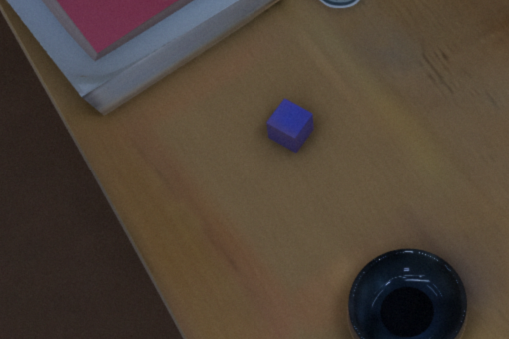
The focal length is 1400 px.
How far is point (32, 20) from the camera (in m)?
1.242
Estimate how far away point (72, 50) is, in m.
1.222
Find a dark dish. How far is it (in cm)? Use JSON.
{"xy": [412, 326], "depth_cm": 111.8}
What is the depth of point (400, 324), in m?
1.119
